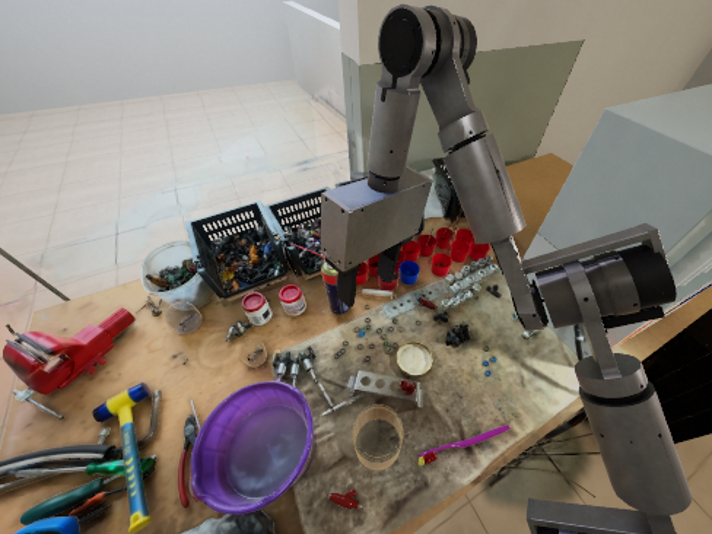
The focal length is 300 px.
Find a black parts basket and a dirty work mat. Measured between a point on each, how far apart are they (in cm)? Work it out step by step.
Black parts basket: at (204, 240), depth ~ 82.5 cm
Dirty work mat: at (463, 406), depth ~ 62.5 cm
Gap in the image plane ~ 76.2 cm
Depth gap = 82.5 - 62.5 = 20.0 cm
Total distance = sqrt(gap in the image plane**2 + depth gap**2) = sqrt(76.2**2 + 20.0**2) = 78.8 cm
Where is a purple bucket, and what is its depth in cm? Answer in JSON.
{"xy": [258, 418], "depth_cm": 54.0}
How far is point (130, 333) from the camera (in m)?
0.705
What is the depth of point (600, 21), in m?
1.060
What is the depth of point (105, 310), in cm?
74.3
